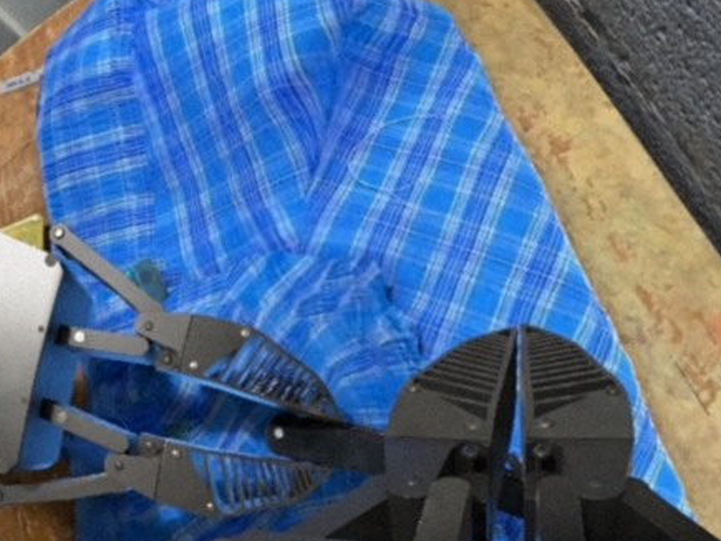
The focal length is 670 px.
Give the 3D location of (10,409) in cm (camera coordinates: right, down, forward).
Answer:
(-12.1, 4.5, 20.7)

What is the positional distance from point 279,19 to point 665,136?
0.669ft

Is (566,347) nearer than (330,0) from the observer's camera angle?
Yes

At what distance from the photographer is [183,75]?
0.34m

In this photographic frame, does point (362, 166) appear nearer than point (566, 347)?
No

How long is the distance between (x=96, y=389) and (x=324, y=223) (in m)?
0.14

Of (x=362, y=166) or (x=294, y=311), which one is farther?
(x=362, y=166)

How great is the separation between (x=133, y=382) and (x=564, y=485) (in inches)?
9.87

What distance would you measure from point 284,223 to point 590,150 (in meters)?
0.16

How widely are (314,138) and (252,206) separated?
4.5 cm

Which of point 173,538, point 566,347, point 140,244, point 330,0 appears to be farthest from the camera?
point 140,244

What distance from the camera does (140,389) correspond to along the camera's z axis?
12.24 inches

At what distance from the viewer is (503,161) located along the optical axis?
0.32m

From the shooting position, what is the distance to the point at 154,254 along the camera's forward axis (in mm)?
345

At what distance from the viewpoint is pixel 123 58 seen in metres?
0.34

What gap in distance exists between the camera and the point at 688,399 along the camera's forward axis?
0.927ft

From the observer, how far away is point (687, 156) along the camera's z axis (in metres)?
0.30

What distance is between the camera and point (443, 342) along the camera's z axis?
1.008ft

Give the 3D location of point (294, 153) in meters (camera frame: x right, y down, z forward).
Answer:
(-0.034, -0.057, 0.330)

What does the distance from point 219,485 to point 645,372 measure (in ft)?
0.67

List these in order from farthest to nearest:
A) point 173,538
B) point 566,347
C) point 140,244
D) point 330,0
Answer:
point 140,244 → point 330,0 → point 173,538 → point 566,347

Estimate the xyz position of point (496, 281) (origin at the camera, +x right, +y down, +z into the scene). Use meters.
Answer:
(0.062, 0.005, 0.305)

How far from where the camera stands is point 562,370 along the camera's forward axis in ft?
0.50
